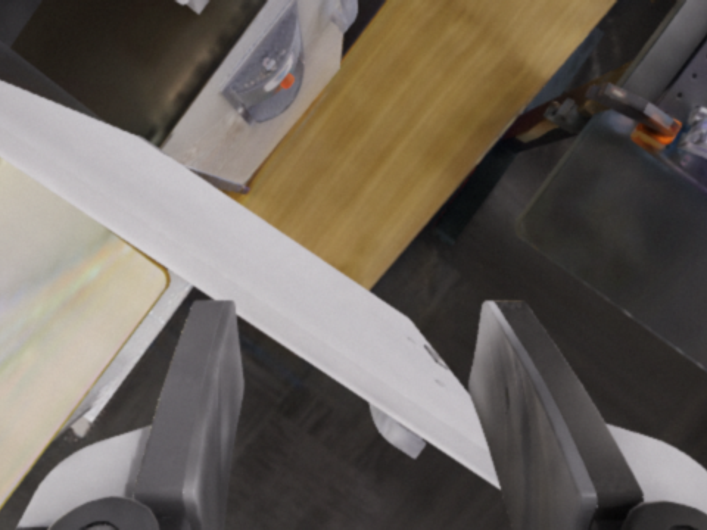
Along the tool axis, the white door seen at x=392, y=374 sits beyond the tool tip by 6.6 centimeters.
Lining the jaws up with the white door seen at x=392, y=374 requires a translation of 2.0 centimeters to the right and 7.2 centimeters down.
Comparing the point at x=262, y=312 with the point at x=248, y=274, the fingertips are nearer to the point at x=262, y=312.
